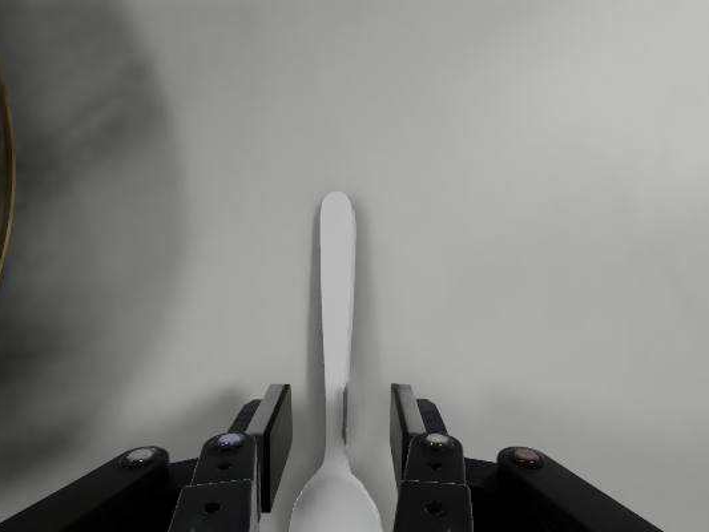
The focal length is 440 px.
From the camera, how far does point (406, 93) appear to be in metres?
0.163

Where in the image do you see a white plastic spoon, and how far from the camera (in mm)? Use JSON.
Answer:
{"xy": [321, 507], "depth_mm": 176}

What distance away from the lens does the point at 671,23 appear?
0.159 metres

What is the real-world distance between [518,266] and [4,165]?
0.184 m

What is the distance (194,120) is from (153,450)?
0.389ft

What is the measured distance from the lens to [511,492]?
91 millimetres

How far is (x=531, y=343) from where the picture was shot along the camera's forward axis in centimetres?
17.2

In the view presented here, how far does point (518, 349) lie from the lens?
6.79 inches

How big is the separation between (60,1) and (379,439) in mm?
206

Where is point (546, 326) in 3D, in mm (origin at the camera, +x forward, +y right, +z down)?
(171, 75, 24)

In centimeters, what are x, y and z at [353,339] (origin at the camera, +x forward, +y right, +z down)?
(17.3, 0.0, 2.9)

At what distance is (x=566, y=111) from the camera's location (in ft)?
0.535

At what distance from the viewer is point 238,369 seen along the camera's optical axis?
0.175 meters

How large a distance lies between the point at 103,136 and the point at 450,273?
0.467 ft

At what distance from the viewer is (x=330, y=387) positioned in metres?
0.163

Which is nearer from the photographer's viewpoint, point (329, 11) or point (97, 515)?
point (97, 515)

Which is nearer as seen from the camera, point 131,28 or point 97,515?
point 97,515

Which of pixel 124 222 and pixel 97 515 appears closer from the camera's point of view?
pixel 97 515
